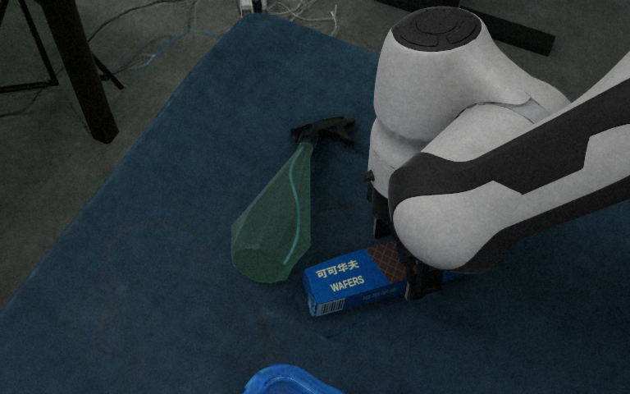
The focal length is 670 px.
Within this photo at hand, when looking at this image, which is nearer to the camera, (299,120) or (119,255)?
(119,255)

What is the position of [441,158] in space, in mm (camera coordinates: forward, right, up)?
(476, 90, 27)

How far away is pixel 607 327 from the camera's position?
79.4 cm

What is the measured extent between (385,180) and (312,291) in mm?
194

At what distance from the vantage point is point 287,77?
3.245 feet

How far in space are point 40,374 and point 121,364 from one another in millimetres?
87

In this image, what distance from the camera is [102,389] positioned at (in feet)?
2.393

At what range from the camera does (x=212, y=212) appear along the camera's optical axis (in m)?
0.858

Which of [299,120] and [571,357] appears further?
[299,120]

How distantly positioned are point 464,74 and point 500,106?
0.037 m

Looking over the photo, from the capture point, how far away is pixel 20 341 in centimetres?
75.5

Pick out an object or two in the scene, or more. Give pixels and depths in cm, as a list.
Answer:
- green spray bottle (286, 222): 75.7 cm
- wafer box (343, 287): 76.1 cm

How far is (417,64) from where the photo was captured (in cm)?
51.6

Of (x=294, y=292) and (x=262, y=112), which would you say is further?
(x=262, y=112)

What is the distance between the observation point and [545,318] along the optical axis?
0.797 metres

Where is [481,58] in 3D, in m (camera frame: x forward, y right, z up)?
(0.513, 0.127, 0.105)

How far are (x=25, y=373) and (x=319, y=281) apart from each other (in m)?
0.337

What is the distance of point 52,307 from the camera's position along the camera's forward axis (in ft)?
2.554
